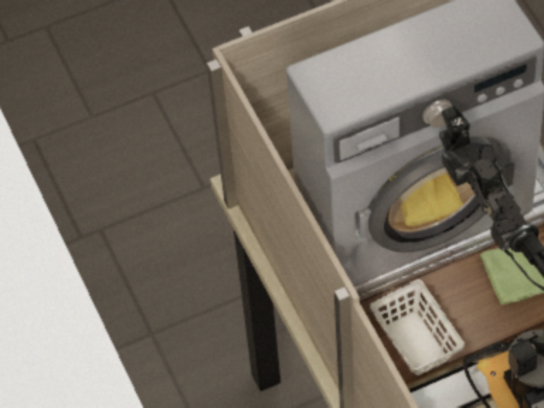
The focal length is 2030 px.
(1) Find the distance between the washing machine soap drawer at (387,129) and the white basket at (411,340). (in meters) Roughly is fine.
Solution: 0.5 m
(2) Can you tell how far the washing machine soap drawer at (387,129) is from the camera in meters? Roughly is fine.
Solution: 3.1 m
(3) Guess how far the white basket at (411,340) is from the lens. (in meters) Roughly is fine.
Solution: 3.4 m
(4) Find out if the spot at (199,118) is farther than 11 m from the camera
Answer yes or no.
Solution: No
(5) camera to the spot at (394,308) distance pls
(in meters) Roughly is fine.
Solution: 3.4 m
(6) closest to cam between the spot at (250,200) and the spot at (165,373)?
Solution: The spot at (250,200)
(7) So how far is the spot at (112,204) from the spot at (394,308) in meters? Roughly is fine.
Solution: 1.4 m
(8) Which is further into the scene, the spot at (407,403) or the spot at (112,204)?
Solution: The spot at (112,204)
